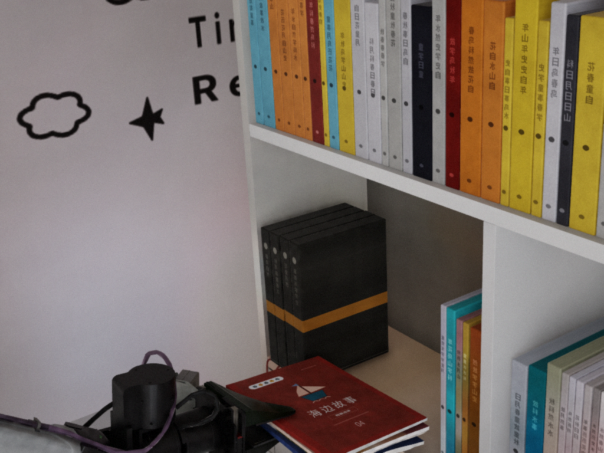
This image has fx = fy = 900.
The point at (x=223, y=26): how much farther than the point at (x=263, y=332) in m? Leave out the unit.
Answer:
1.10
Could you estimate how far the red storybook at (x=331, y=413) is from the camera in m? Leave out the unit.
Answer:
1.17
Find the real distance, not the image one, between the point at (x=143, y=439) and the shelf book at (x=277, y=266). In m, please. Leave out the unit.
Answer:
0.36
